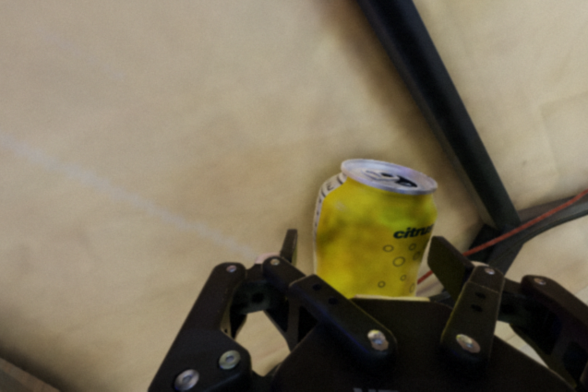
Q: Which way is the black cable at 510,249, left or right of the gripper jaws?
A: Right.
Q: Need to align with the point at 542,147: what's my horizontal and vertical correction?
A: 7.2 in right and 2.2 in up.
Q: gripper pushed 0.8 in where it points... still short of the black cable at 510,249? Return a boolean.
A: True
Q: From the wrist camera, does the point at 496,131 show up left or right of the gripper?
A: Right.
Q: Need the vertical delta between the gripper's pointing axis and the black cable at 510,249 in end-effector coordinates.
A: 1.3 in down.
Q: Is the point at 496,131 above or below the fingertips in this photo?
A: Above.
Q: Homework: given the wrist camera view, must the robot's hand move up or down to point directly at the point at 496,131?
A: Up.
